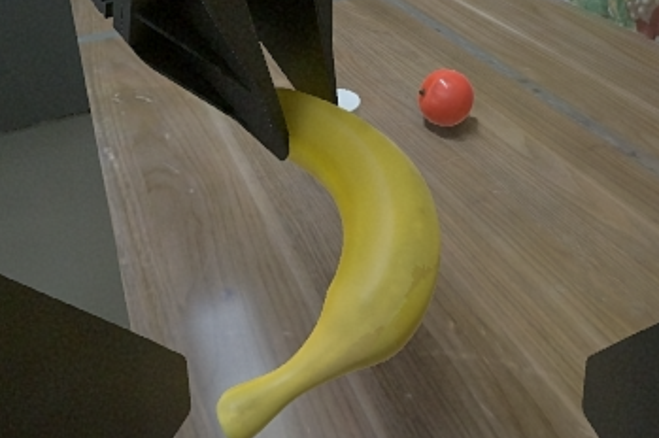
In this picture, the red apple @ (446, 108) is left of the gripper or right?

right

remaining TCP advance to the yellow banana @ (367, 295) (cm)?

approx. 4.8 cm

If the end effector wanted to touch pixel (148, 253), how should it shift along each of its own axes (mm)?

left by 184 mm; down by 54 mm; forward by 236 mm

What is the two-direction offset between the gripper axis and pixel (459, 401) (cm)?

right by 4.2 cm; down by 11.9 cm

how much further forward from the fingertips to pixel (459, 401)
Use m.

approx. 0.155 m

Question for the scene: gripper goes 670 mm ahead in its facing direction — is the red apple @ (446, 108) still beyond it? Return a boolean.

false

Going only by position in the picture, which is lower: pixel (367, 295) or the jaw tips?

the jaw tips

